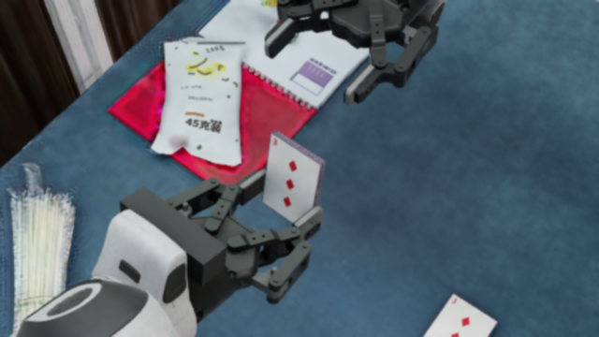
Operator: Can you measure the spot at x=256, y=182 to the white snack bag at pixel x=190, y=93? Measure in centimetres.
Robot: I get 34.4 cm.
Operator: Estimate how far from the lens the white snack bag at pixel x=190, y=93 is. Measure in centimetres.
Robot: The depth is 107.8 cm.
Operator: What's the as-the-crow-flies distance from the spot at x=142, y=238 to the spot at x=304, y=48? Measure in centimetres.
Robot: The distance is about 59.9 cm.
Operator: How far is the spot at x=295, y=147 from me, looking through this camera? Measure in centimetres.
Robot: 72.9 cm, roughly.
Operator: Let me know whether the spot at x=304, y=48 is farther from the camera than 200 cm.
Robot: No
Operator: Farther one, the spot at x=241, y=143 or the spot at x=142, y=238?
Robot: The more distant is the spot at x=241, y=143.
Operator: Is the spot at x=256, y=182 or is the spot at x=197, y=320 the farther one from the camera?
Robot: I think the spot at x=256, y=182.
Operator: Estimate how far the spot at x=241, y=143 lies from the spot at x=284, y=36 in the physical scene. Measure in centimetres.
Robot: About 31.3 cm apart.
